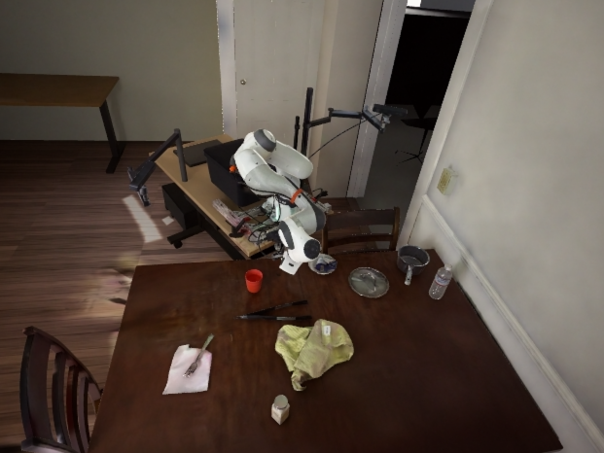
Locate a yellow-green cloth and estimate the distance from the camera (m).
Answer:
(312,360), 1.339 m

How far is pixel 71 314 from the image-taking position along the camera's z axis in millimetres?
2349

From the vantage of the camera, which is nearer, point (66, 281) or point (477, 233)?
point (477, 233)

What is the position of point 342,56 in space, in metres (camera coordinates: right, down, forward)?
(0.313, -1.301, 2.810)

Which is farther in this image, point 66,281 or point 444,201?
point 66,281

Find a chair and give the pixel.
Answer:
[34,367]

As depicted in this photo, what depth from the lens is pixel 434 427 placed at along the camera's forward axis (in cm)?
123.5

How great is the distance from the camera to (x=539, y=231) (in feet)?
4.27

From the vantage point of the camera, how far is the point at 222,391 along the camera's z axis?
1275mm

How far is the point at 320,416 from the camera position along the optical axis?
48.56 inches

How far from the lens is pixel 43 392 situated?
1108 mm

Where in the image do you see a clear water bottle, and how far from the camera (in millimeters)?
[445, 277], 1584 millimeters

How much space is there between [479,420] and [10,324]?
2.61 metres

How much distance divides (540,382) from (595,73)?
103.8 centimetres

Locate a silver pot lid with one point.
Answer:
(365, 276)

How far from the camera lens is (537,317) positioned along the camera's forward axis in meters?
1.32

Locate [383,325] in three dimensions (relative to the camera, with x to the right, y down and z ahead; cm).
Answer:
(34.6, 41.8, 154.8)

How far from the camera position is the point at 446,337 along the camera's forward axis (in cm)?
152.3

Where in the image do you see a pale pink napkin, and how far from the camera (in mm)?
(194,381), 1293 mm

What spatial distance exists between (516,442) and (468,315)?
1.719 ft

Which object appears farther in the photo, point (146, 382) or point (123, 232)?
point (123, 232)

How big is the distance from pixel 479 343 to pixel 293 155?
1141mm
